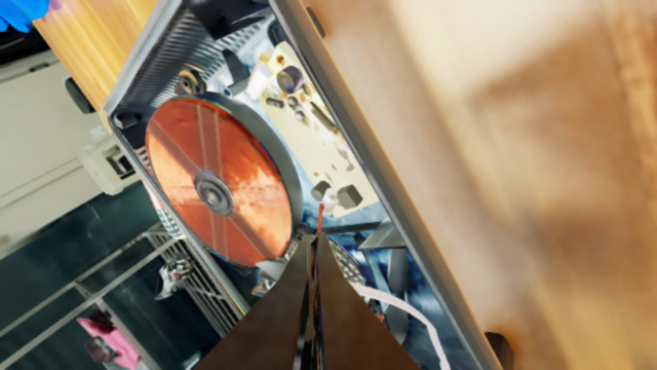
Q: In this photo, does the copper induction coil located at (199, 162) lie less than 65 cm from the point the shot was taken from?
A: Yes.
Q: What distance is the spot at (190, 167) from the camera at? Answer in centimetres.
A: 29.3 cm.
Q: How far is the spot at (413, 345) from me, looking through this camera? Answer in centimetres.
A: 28.3 cm.
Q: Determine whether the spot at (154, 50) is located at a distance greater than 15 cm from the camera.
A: Yes.
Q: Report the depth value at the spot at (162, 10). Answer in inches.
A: 8.0 in.
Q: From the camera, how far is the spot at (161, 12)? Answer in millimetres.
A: 205 mm.
